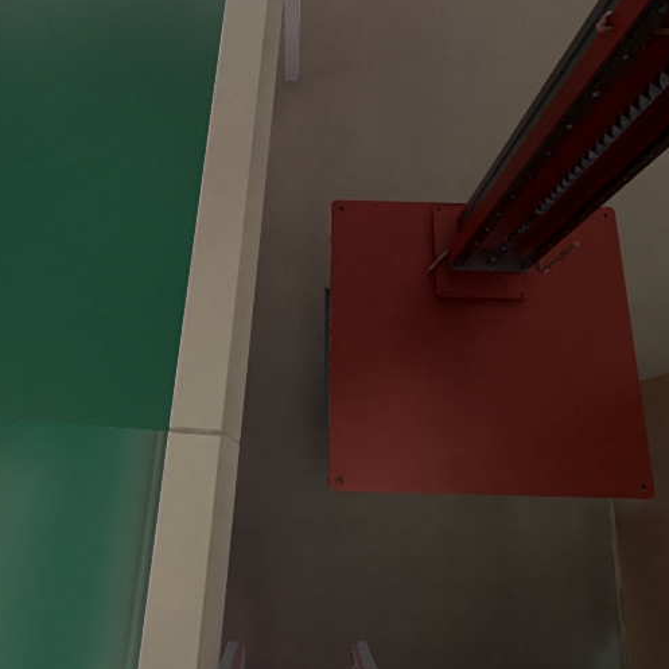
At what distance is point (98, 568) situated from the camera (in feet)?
0.823

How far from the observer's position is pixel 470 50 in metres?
1.412

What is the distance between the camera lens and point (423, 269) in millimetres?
882

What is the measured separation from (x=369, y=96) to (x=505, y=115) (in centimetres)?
38.1

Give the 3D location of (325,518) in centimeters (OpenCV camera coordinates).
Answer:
(-2.4, 42.2, 94.9)

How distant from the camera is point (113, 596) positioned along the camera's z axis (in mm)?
247

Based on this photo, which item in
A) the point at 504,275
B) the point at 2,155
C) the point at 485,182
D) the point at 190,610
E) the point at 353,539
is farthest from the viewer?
the point at 353,539

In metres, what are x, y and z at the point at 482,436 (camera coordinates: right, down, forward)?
(0.258, 0.188, 0.788)

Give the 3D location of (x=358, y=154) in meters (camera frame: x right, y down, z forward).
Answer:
(0.057, -0.476, 1.266)

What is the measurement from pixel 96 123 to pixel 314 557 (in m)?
0.885

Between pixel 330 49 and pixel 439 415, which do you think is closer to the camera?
pixel 439 415

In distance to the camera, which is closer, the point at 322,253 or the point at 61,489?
the point at 61,489

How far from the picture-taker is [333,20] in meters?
1.404

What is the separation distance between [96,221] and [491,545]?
1.005 metres

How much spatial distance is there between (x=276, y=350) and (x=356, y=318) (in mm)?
300

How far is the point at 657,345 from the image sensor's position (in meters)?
1.168

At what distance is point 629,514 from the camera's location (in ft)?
3.182

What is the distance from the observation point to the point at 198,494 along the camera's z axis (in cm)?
26.1

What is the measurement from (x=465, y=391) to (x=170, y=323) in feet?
2.050

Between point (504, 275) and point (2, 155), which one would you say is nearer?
point (2, 155)

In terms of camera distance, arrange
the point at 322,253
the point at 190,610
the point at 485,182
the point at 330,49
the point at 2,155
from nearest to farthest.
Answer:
the point at 190,610 → the point at 2,155 → the point at 485,182 → the point at 322,253 → the point at 330,49

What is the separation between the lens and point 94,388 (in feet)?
0.943

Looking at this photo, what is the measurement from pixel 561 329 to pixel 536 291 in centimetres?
8.5
